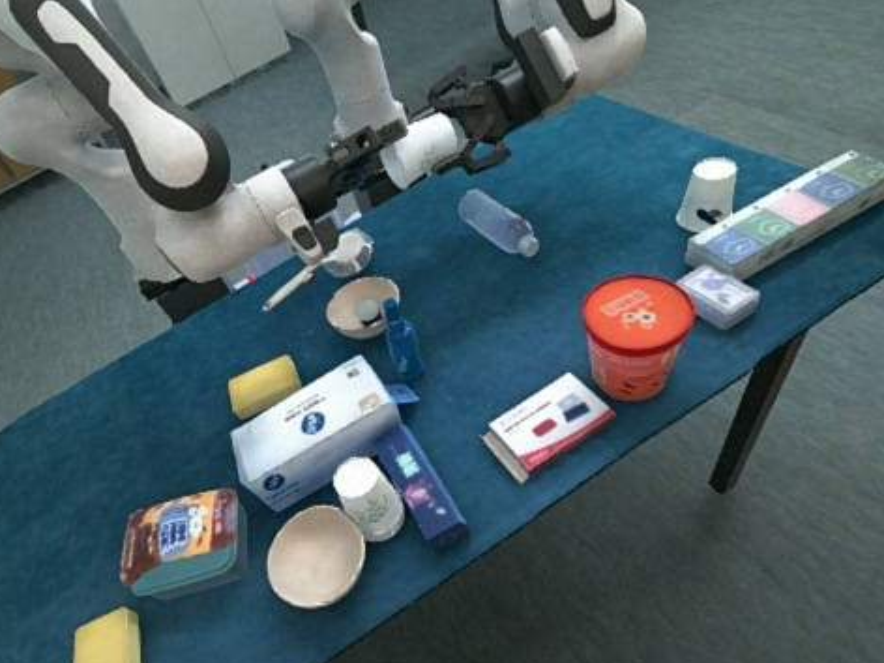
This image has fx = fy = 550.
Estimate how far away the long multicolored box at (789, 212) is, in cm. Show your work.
True size ≈ 8.7 cm
Opposite edges: (777, 190), (806, 243)
Size in the image = √((806 − 777)² + (243 − 190)²) = 60 px
Depth = focal length × true size / size in the image = 550 × 8.7 / 60 = 79.8 cm
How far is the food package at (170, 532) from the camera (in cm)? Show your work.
True size ≈ 16.2 cm
Opposite edges: (121, 552), (235, 507)
Size in the image = √((235 − 121)² + (552 − 507)²) = 123 px
Depth = focal length × true size / size in the image = 550 × 16.2 / 123 = 72.4 cm
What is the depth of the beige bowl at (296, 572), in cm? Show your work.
True size ≈ 11.6 cm
Opposite edges: (316, 505), (316, 606)
Size in the image = 606 − 505 = 101 px
Depth = focal length × true size / size in the image = 550 × 11.6 / 101 = 63.2 cm
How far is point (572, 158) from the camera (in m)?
1.044
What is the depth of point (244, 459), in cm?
70.3
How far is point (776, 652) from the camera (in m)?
1.118
